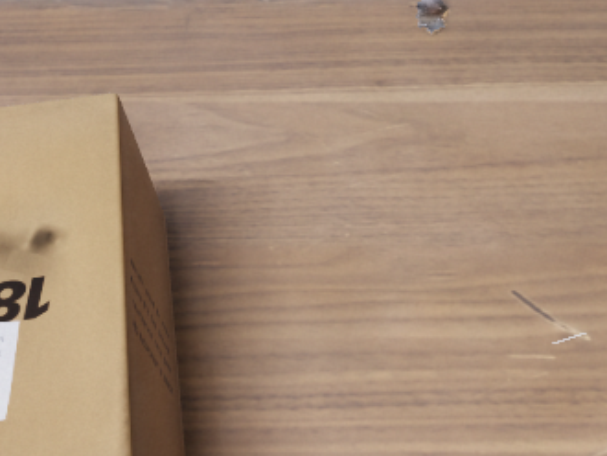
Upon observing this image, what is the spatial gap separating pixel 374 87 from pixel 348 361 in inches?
5.72

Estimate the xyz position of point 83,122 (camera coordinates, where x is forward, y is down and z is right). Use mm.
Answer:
(356, -38, -79)

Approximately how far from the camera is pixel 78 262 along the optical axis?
0.33 meters

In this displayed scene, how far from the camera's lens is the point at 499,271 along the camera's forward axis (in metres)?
0.41

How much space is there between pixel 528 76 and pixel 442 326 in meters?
0.14

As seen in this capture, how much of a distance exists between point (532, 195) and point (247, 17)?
0.18m

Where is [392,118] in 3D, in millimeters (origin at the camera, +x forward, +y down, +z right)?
(455, -52, 43)

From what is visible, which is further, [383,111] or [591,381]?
[383,111]

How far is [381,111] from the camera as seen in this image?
45.8 cm

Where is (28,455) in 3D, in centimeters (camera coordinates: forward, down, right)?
(29.0, 6.7, -8.1)

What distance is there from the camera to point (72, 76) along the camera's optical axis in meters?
0.48

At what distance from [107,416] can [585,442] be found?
18.4 cm

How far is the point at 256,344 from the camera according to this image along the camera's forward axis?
1.305 feet

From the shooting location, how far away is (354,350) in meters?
0.39

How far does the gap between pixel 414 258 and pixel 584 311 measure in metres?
0.07

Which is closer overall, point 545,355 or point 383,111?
point 545,355

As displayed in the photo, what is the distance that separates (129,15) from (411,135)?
0.16m

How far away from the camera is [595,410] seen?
370mm

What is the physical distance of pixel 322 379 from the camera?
0.39m

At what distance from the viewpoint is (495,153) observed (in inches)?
17.32
